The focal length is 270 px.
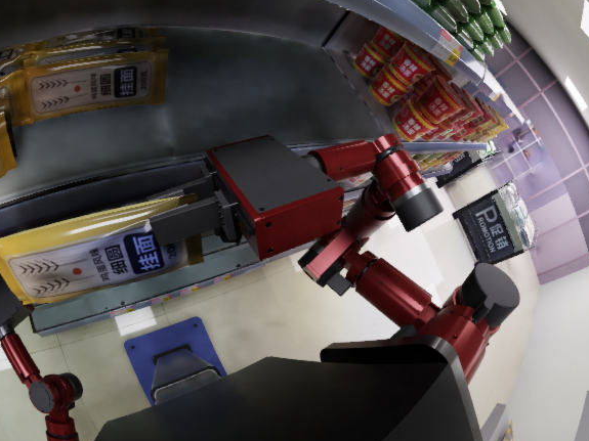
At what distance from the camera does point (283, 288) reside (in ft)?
4.973

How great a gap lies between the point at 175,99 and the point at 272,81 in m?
0.221

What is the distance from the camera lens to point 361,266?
48.5cm

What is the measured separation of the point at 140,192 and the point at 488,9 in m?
0.581

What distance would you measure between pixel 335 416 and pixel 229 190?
197mm

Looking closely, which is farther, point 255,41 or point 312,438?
point 255,41

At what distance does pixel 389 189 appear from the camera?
0.312 m

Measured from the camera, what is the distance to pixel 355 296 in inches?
68.17

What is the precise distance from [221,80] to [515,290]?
2.050ft

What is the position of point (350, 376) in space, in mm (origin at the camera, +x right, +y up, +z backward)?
(47, -132, -195)

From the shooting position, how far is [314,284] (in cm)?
162.2

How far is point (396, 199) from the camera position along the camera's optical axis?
11.94 inches

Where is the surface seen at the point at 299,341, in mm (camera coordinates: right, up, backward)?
(27, -693, -1422)

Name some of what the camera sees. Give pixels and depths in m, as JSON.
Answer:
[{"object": "yellow packet", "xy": [134, 253], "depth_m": 0.213}, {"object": "red noodle tub", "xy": [381, 88], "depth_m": 0.666}]

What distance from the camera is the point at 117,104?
297 mm

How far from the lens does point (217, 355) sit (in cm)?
116.5

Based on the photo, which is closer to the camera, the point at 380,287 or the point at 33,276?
the point at 33,276

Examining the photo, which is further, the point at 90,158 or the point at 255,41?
the point at 255,41
